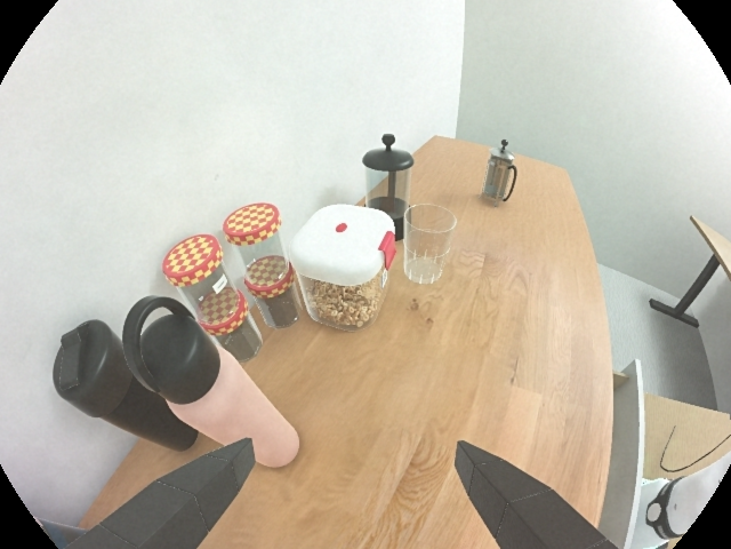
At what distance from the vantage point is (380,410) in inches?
13.85

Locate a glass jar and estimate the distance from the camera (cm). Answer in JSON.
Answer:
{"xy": [206, 293], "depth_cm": 29.0}

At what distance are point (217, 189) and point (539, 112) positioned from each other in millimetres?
1786

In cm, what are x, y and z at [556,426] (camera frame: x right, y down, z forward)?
(27.8, 22.0, 30.5)

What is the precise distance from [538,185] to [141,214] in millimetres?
1082

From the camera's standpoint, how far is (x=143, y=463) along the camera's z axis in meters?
0.261

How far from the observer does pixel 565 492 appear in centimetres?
23.1

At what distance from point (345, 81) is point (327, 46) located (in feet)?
0.327

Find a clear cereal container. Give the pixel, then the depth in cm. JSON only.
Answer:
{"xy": [336, 245], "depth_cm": 37.6}

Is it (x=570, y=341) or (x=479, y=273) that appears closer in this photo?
(x=570, y=341)

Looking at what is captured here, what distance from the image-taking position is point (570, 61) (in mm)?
977

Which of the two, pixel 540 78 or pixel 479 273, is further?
pixel 540 78

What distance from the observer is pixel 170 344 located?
0.451 feet

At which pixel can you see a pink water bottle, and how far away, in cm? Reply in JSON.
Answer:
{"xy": [232, 392], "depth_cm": 16.9}

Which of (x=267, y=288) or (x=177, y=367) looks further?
(x=267, y=288)

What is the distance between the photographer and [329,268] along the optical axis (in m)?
0.349

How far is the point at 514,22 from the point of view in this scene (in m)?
0.986

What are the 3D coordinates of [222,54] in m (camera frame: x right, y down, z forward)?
(-0.181, -0.278, 0.250)

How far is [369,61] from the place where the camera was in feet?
1.761

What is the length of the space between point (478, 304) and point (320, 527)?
0.426 m
